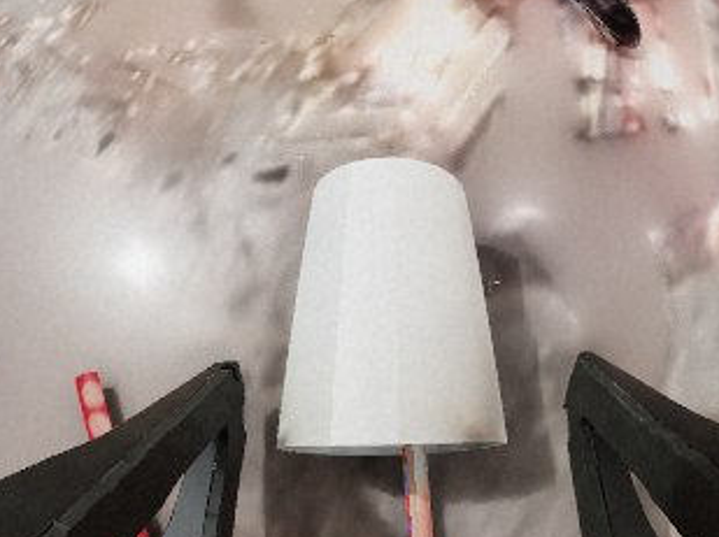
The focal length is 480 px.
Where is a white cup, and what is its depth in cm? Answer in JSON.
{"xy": [347, 382], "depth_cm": 7.4}
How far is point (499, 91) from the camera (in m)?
0.150
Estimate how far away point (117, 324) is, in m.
0.114
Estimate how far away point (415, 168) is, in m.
0.097
